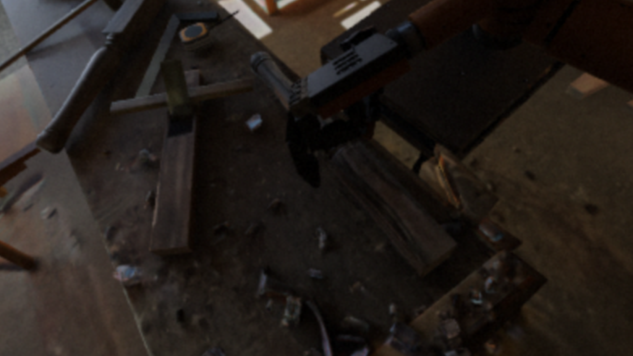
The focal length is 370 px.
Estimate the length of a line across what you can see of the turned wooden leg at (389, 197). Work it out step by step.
Real span: about 7.0 cm
Endpoints: (367, 216), (402, 187)
Span in pixels = sqrt((402 - 367)^2 + (216 - 187)^2) = 45 px
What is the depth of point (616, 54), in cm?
39.9
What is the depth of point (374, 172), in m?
0.56
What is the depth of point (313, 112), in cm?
44.4
